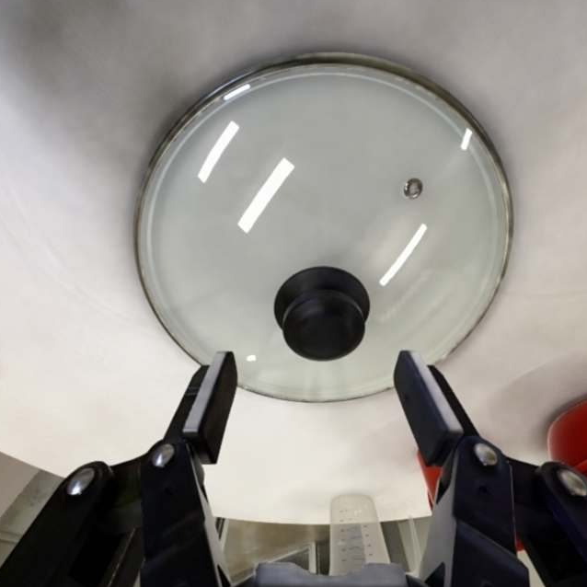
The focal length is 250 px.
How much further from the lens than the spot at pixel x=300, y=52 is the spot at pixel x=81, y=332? approx. 10.2 centimetres
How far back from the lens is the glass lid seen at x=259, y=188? approx. 12.6 centimetres
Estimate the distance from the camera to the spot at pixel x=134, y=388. approx. 25.4 centimetres
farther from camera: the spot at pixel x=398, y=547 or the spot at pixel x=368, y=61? the spot at pixel x=398, y=547
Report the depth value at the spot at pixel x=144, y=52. approx. 11.9 centimetres
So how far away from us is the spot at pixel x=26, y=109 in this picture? approx. 13.4 centimetres
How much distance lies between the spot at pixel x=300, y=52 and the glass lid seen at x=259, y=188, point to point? approx. 6.5 centimetres
